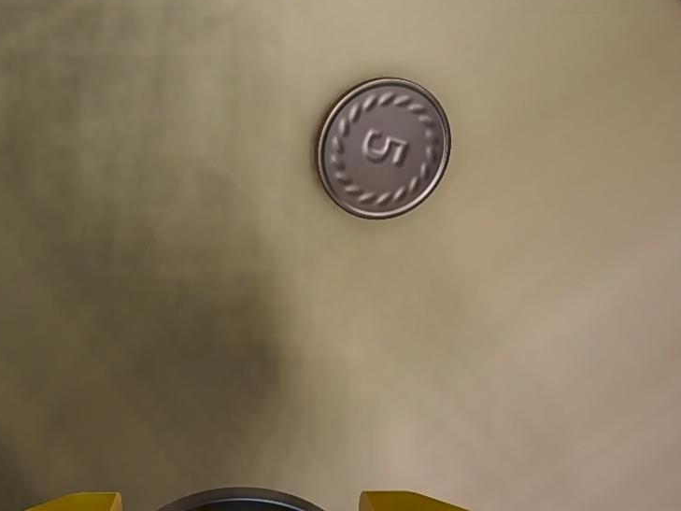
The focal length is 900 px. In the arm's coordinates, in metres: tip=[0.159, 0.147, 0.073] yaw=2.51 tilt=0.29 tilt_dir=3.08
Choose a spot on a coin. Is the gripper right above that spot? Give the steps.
Coin: pixel (355, 156)
Going straight down, the gripper lands at: (139, 310)
Gap right in the image ≈ 0.036 m
Gap up in the image ≈ 0.024 m
Image right, in the arm's axes = (cos(yaw), sin(yaw)) = (cos(2.51), sin(2.51)) = (-0.807, 0.590)
Image up, in the arm's axes = (-sin(yaw), cos(yaw)) = (-0.590, -0.807)
Move = gap right × image right + gap up × image up = 0.036 × (-0.807, 0.590) + 0.024 × (-0.590, -0.807) = (-0.043, 0.002) m
New position = tip + move = (0.159, 0.147) + (-0.043, 0.002) = (0.116, 0.149) m
Distance to move = √((-0.043)² + 0.002²) = 0.043 m
Lined up (within 0.02 m)? 0.043 ≥ 0.02, so no
